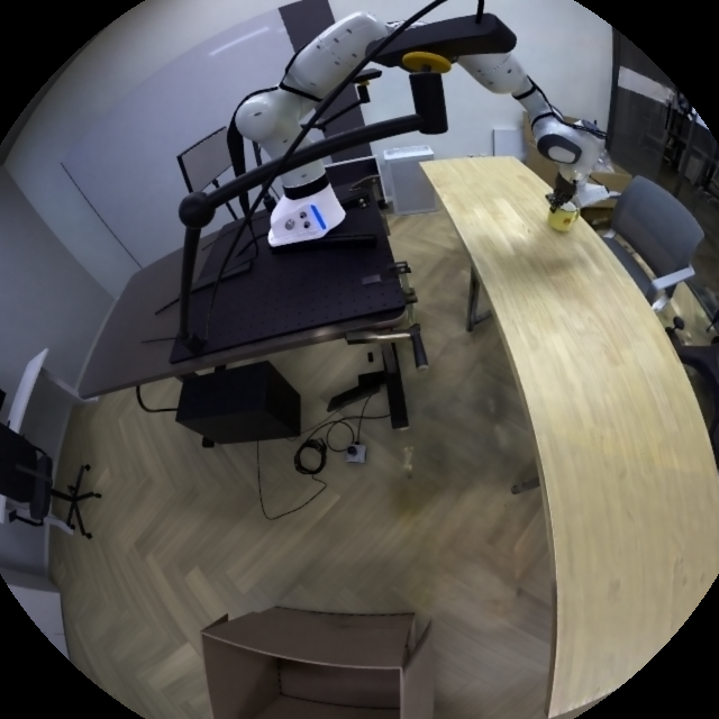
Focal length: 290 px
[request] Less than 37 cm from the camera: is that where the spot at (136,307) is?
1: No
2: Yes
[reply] 1
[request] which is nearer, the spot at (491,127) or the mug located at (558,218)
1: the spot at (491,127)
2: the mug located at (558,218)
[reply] 2
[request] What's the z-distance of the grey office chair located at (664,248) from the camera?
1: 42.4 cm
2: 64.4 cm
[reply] 2
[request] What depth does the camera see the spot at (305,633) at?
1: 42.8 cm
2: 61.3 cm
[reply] 2
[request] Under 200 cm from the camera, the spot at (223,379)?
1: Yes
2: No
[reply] 1
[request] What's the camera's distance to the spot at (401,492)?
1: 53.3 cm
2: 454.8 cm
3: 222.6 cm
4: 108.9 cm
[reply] 4
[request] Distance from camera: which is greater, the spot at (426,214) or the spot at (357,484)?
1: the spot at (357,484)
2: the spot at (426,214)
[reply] 2
